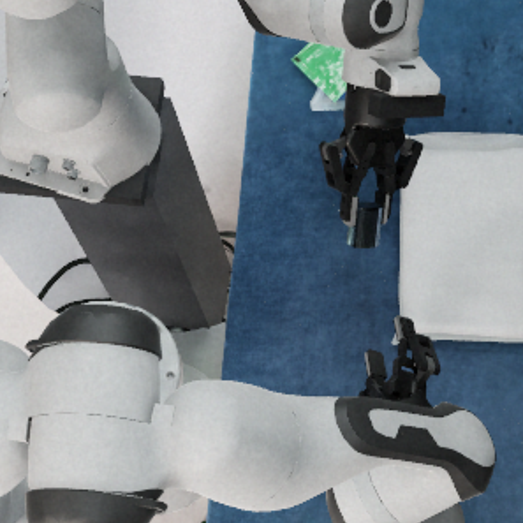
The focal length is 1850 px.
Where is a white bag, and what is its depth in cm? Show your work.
Position in the image: (458, 250)
Edge pixels: (471, 339), (475, 134)
Apparent size = sqrt((475 - 471)^2 + (339 - 134)^2) = 205 px
Actual size: about 27.1 cm
Distance from the camera = focal length * actual size / apparent size = 1850 * 27.1 / 205 = 244.6 cm
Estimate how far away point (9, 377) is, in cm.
165.8
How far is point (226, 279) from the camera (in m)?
3.07
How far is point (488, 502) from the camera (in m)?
2.24
